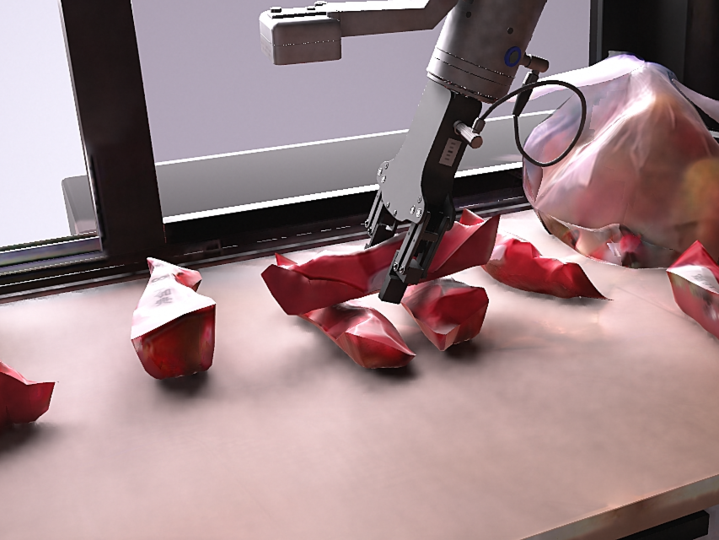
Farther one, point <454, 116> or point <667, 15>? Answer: point <667, 15>
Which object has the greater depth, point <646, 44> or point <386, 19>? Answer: point <646, 44>
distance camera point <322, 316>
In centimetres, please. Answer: ~61.6cm
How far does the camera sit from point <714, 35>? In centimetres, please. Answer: ~87.3cm
